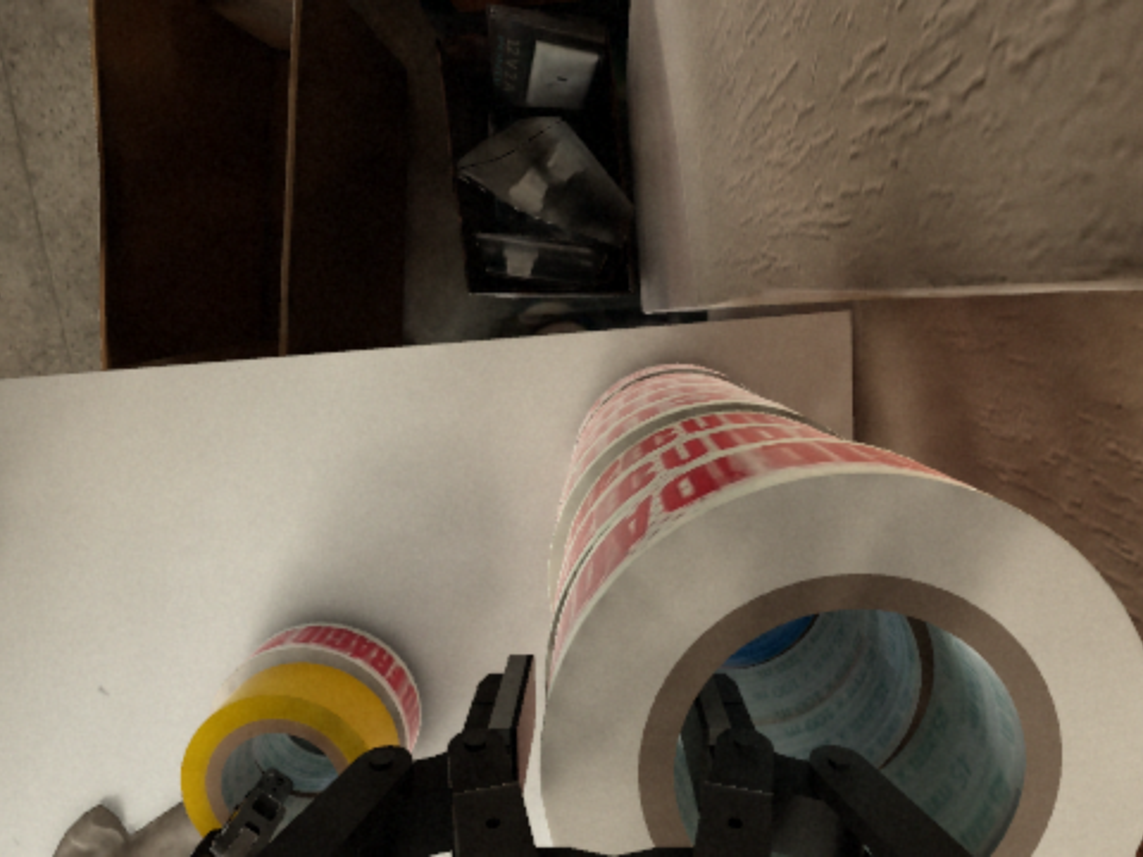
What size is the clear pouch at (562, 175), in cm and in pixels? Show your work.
True size: about 20.9 cm
Endpoints: (487, 138), (633, 211)
Apparent size = sqrt((633 - 487)^2 + (211 - 138)^2) = 163 px
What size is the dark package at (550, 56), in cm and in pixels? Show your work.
True size: about 14.0 cm
Endpoints: (491, 55), (602, 58)
Apparent size = sqrt((602 - 491)^2 + (58 - 55)^2) = 111 px
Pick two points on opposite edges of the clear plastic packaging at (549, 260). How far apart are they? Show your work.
True size: about 16.1 cm
Endpoints: (481, 253), (602, 267)
Apparent size = sqrt((602 - 481)^2 + (267 - 253)^2) = 122 px
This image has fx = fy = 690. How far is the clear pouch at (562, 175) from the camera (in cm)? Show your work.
Depth = focal length * true size / apparent size = 690 * 20.9 / 163 = 88.5 cm
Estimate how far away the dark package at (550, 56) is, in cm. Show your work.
Depth = focal length * true size / apparent size = 690 * 14.0 / 111 = 87.0 cm
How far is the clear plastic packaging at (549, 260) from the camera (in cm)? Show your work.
Depth = focal length * true size / apparent size = 690 * 16.1 / 122 = 91.1 cm
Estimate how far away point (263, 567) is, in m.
0.50
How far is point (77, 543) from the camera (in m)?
0.50
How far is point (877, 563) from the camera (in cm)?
14.8
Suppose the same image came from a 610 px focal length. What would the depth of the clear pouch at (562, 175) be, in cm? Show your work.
Depth = focal length * true size / apparent size = 610 * 20.9 / 163 = 78.2 cm
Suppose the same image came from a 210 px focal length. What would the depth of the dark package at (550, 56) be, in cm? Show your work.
Depth = focal length * true size / apparent size = 210 * 14.0 / 111 = 26.5 cm
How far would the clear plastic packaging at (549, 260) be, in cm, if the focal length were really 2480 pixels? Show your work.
Depth = focal length * true size / apparent size = 2480 * 16.1 / 122 = 327.3 cm
